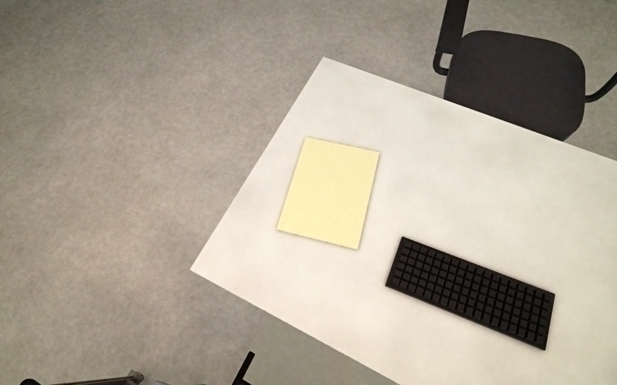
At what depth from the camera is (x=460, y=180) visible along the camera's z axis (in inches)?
38.97

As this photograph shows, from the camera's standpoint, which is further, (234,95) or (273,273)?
(234,95)

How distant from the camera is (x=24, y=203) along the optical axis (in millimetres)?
1839

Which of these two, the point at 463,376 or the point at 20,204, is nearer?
the point at 463,376

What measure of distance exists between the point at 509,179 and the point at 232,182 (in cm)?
122.8

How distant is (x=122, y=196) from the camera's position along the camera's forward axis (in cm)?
182.8

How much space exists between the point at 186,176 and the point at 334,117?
1.03 meters

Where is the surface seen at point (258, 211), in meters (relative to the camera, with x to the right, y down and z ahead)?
(-0.132, 0.049, 0.985)

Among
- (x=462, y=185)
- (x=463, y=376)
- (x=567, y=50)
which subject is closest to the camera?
(x=463, y=376)

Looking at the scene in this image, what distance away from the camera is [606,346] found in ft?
2.68

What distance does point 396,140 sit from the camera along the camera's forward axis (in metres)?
1.05

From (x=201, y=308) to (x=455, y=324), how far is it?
1.10 meters

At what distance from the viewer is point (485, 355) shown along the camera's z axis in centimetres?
82.2

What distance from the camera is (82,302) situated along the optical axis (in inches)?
64.32

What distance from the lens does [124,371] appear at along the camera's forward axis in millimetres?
1515

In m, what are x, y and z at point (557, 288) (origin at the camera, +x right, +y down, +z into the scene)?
(0.576, 0.221, 0.870)

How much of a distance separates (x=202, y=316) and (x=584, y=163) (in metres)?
1.45
